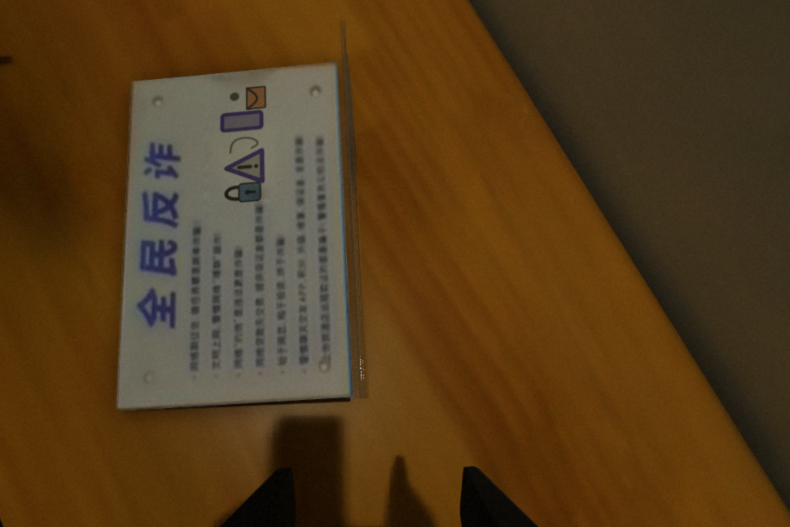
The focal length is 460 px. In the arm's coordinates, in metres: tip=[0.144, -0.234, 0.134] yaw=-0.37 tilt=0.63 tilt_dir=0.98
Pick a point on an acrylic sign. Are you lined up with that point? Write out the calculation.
Acrylic sign: pixel (234, 256)
Going straight down, the gripper lands at: (343, 449)
Offset right in the picture ≈ -0.049 m
Offset up in the picture ≈ 0.081 m
Picture right, in the arm's axes = (cos(yaw), sin(yaw)) = (cos(-0.37), sin(-0.37)) = (0.932, -0.362)
Picture up, in the arm's axes = (-sin(yaw), cos(yaw)) = (0.362, 0.932)
Move = offset right * picture right + offset up * picture up = -0.049 * (0.932, -0.362) + 0.081 * (0.362, 0.932) = (-0.016, 0.093) m
Target = tip + move = (0.144, -0.234) + (-0.016, 0.093) = (0.128, -0.141) m
Length of the move = sqrt((-0.016)^2 + 0.093^2) = 0.094 m
Lined up (within 0.02 m)? 0.094 >= 0.02, so no
